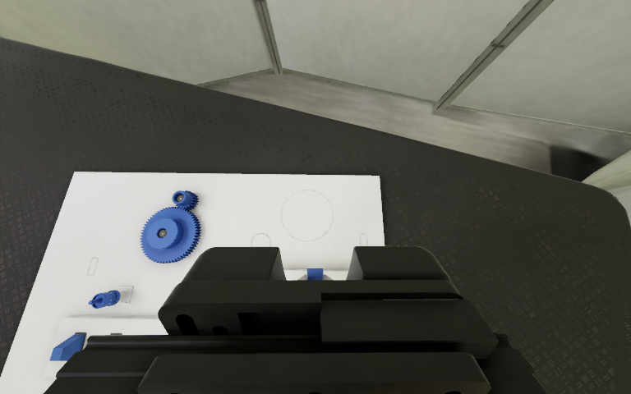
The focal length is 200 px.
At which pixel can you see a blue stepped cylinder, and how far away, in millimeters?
[103,297], 195 millimeters

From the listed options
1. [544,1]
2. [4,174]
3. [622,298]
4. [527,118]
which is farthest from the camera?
[527,118]

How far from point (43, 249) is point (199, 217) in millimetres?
183

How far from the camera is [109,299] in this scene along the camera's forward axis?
0.644 feet

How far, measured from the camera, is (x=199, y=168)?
0.864ft

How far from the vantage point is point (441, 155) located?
0.868ft

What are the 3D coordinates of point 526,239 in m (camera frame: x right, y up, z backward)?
(0.246, -0.049, -0.238)

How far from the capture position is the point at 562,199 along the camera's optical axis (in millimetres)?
251

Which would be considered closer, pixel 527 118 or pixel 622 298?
pixel 622 298

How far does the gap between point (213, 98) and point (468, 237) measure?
0.380m

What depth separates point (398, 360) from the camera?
3.0 cm

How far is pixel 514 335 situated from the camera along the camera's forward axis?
0.211 m

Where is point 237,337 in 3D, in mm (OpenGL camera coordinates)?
(-15, -27, -39)

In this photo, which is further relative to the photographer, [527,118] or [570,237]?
[527,118]

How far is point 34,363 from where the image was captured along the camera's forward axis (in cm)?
20.2

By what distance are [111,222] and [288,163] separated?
0.719ft

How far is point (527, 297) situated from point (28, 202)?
59.5 cm

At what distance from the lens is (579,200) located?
24.9 centimetres
